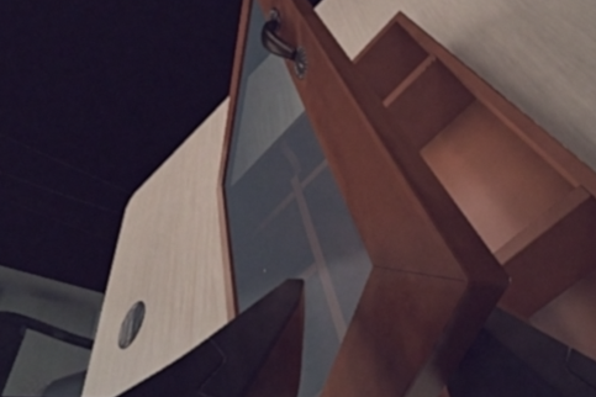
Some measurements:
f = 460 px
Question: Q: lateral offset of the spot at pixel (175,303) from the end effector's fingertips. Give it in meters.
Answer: left by 0.159

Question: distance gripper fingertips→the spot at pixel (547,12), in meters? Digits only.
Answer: 0.258

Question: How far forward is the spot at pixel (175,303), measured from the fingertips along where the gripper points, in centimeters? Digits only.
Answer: 31.0

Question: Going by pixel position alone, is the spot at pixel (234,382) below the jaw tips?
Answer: yes

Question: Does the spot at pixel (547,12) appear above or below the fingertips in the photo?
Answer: above

